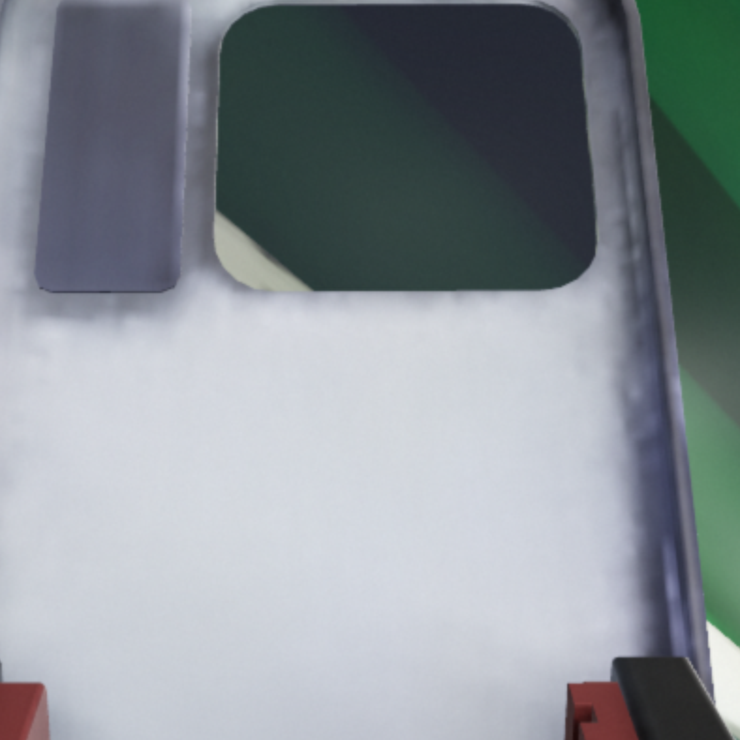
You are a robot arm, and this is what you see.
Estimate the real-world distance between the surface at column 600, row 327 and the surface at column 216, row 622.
38 mm
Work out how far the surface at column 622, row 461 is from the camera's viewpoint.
108 mm
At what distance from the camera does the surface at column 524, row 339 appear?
112 mm
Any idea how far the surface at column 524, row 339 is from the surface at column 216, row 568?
30 mm
